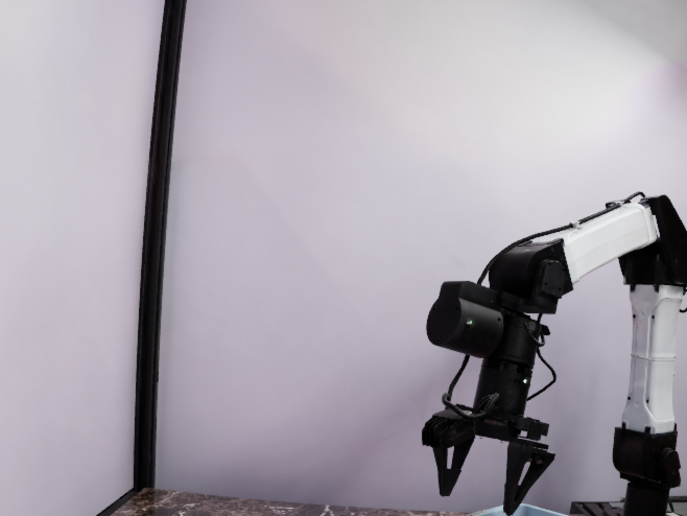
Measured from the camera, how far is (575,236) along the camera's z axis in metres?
0.765

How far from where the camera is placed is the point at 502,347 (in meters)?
0.716

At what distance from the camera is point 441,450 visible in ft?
2.393

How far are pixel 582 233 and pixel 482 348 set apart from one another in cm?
19.7

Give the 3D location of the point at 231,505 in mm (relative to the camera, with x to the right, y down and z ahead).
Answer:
(-166, 369, 980)

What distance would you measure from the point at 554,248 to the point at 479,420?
0.203 meters

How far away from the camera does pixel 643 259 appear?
2.824ft

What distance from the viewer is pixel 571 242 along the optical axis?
2.474 ft

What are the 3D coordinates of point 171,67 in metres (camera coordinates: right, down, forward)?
(-0.287, -0.327, 1.123)

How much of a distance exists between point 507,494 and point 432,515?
0.356 metres

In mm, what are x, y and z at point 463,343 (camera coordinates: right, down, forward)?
(121, 84, 685)

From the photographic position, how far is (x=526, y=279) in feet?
2.345

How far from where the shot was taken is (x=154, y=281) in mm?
1100

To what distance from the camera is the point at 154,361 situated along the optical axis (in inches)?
43.90

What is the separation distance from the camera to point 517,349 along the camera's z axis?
712 mm

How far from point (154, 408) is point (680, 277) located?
0.837 meters
